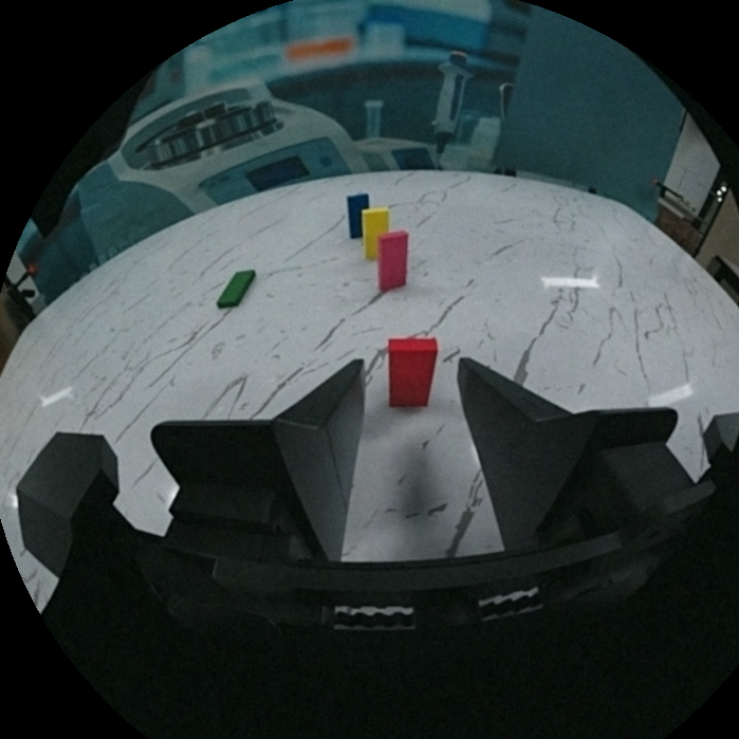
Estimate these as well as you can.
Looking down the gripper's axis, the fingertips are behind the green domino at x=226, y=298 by 10.5 cm.
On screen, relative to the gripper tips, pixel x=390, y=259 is higher.
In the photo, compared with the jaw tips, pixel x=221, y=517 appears lower.
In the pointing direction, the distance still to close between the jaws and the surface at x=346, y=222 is 23.2 cm.
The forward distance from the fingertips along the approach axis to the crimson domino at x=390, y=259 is 9.9 cm.
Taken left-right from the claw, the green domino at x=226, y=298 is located 13.5 cm to the left.
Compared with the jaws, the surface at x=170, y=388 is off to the left.
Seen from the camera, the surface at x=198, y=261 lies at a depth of 23.4 cm.
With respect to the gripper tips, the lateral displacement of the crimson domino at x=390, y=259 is 0.7 cm to the left.
